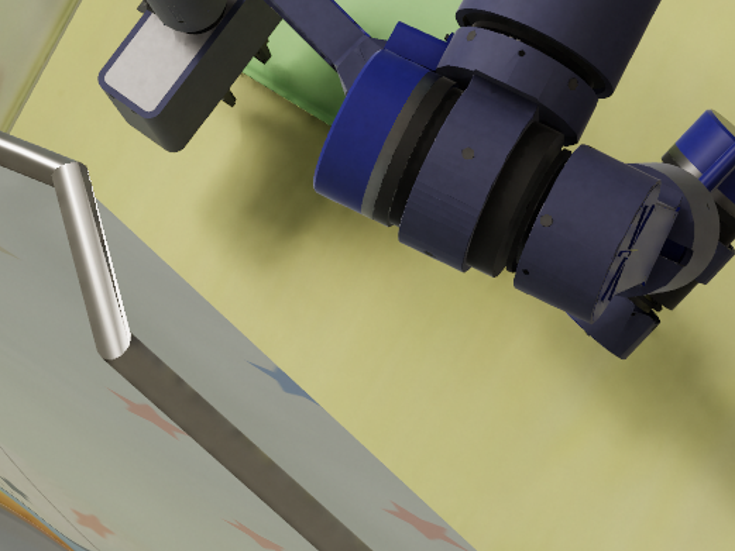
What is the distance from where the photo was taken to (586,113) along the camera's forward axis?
3697 mm

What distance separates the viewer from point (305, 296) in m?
4.361

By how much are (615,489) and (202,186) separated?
1.291ft

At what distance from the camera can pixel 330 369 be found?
432.8 centimetres

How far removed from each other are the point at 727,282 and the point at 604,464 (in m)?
0.133

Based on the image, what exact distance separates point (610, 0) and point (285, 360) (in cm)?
71.2

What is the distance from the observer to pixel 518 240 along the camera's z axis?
3.666 metres

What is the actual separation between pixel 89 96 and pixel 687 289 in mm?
597

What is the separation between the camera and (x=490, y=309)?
169.03 inches

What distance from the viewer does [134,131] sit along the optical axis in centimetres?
447.9

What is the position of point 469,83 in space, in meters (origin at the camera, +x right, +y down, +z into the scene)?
(0.053, -0.101, 3.706)

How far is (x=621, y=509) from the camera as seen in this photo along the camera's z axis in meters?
4.187

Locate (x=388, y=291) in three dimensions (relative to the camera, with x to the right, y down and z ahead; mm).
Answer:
(13, 10, 4334)

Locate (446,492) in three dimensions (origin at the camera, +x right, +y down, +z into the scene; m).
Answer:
(0.048, 0.131, 4.249)

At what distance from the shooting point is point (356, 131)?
366.9 centimetres

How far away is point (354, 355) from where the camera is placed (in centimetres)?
432.4
